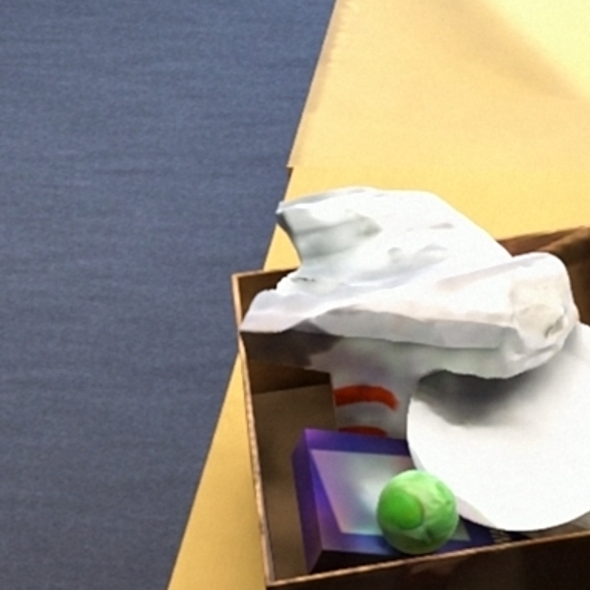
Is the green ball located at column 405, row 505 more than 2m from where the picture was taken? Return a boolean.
true
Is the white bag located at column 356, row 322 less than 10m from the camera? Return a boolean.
true
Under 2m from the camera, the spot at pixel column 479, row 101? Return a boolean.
false
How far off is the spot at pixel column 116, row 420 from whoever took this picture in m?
5.72m
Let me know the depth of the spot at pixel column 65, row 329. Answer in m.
5.89m
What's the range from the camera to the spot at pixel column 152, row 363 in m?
5.81m
